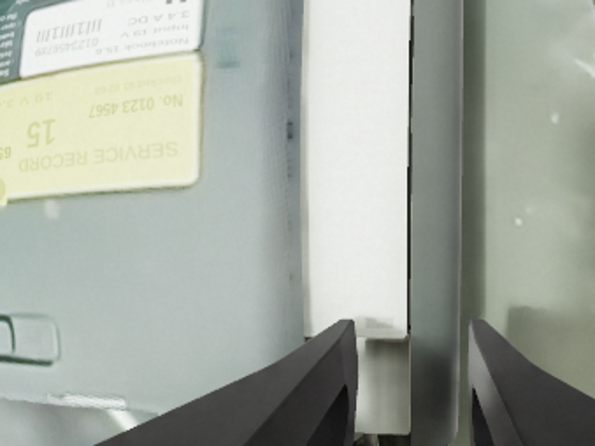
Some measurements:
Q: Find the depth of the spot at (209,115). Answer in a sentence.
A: The picture puts the spot at (209,115) at a depth of 0.124 metres.
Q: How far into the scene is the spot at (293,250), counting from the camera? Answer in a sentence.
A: In camera coordinates, the spot at (293,250) has a depth of 0.122 metres.
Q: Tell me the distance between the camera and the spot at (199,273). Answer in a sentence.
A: Measured from the camera, the spot at (199,273) is 0.125 metres away.
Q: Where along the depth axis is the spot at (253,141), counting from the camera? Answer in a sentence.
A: The picture puts the spot at (253,141) at a depth of 0.122 metres.
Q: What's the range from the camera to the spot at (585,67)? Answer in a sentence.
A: Along the camera's viewing axis, the spot at (585,67) is 0.137 metres out.
